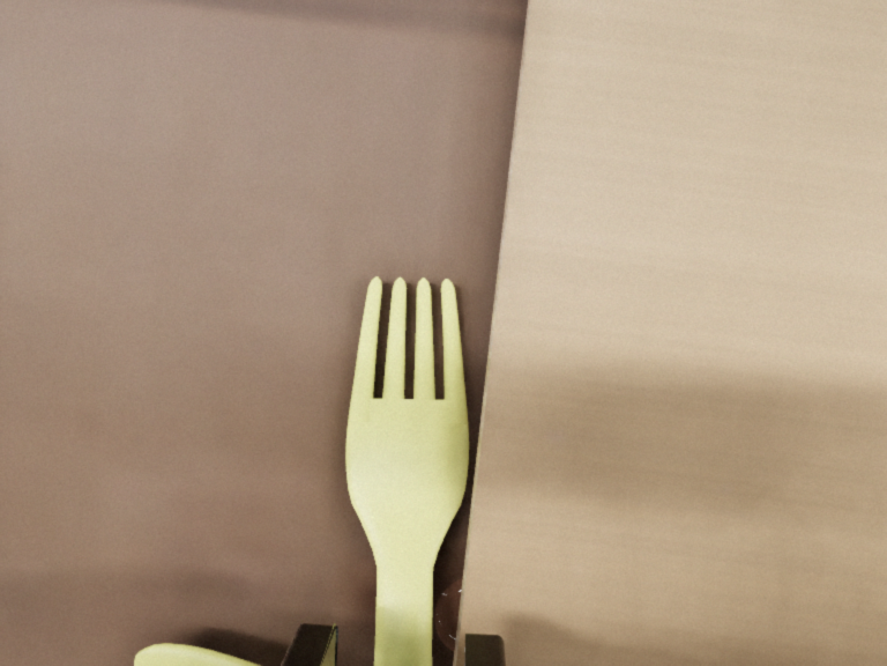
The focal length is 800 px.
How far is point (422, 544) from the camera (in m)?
0.175
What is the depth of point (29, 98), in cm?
18.0
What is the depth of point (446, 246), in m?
0.180
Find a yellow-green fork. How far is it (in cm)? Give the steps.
Position in the image: (401, 504)
Edge pixels: (346, 471), (467, 471)
Size in the image = 467 - 346 = 121 px
Physical size ≈ 2.7 cm
Distance = focal length · physical size / size in the image = 800 · 2.7 / 121 = 17.9 cm
